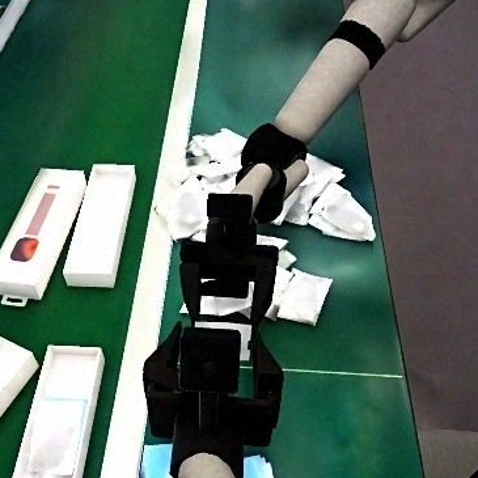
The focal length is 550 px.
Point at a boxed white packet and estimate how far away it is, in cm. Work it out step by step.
Pixel: (50, 456)
Edge pixels: (49, 473), (61, 400)
Span in the image = √((61 - 49)² + (473 - 400)²) = 74 px
Physical span ≈ 8.6 cm
Depth = focal length × physical span / span in the image = 550 × 8.6 / 74 = 63.9 cm
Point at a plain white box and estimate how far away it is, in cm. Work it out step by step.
Pixel: (105, 236)
Edge pixels: (77, 220), (125, 230)
Span in the image = √((125 - 77)² + (230 - 220)²) = 49 px
Physical span ≈ 7.7 cm
Depth = focal length × physical span / span in the image = 550 × 7.7 / 49 = 86.4 cm
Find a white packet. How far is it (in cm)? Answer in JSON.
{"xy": [183, 219], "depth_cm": 81.4}
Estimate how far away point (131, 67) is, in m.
1.15
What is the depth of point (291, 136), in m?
0.65
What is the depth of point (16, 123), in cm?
105.7
